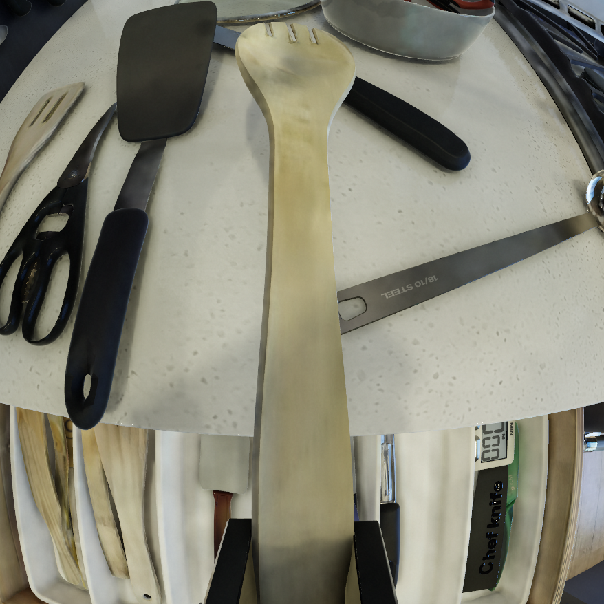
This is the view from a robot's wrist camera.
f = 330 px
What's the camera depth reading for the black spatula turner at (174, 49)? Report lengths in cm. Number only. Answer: 18.4
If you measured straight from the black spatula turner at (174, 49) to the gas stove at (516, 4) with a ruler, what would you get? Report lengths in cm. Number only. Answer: 47.2
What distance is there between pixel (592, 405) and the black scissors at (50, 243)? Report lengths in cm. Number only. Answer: 48.7
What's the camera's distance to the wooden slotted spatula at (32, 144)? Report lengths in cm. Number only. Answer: 19.6
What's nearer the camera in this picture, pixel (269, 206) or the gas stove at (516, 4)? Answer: pixel (269, 206)
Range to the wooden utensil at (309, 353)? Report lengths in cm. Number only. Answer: 7.0
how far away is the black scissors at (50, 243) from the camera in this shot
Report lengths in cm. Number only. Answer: 17.0
